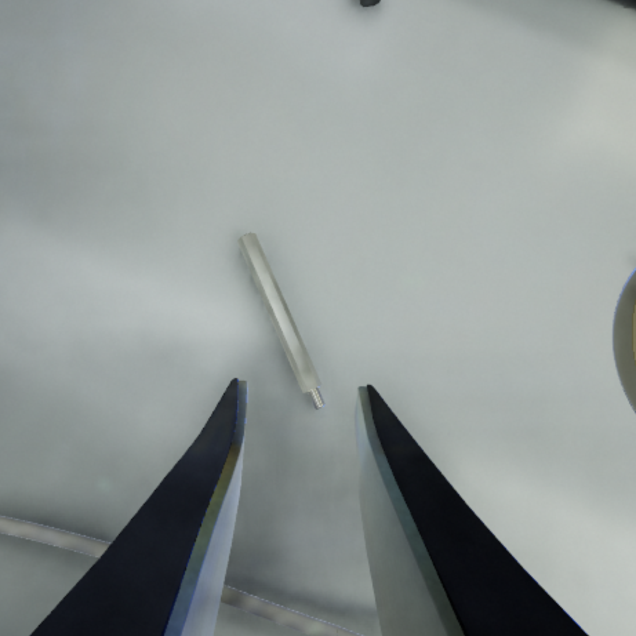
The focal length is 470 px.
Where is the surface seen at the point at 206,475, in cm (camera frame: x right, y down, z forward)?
(-1.7, 2.4, 7.0)

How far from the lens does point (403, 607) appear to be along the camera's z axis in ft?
0.22

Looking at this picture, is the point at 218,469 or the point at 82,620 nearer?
the point at 82,620

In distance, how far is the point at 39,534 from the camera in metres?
0.11

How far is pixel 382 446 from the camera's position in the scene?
7.9 centimetres

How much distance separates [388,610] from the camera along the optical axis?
7.6cm

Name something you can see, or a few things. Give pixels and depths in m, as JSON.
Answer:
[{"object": "metal spacer", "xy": [284, 329], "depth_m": 0.123}]

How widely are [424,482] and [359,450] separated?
2.0 cm

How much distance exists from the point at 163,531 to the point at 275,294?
7.2 centimetres

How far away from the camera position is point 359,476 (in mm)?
90

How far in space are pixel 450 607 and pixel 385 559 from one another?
0.74 inches

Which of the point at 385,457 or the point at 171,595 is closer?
the point at 171,595

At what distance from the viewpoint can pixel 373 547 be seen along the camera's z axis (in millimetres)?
82

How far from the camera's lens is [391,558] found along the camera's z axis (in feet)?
0.24

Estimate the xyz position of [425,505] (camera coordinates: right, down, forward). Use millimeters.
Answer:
(15, 26, 69)

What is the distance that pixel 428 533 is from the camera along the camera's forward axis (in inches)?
2.55

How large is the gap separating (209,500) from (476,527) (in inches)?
1.45

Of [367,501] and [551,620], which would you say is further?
[367,501]
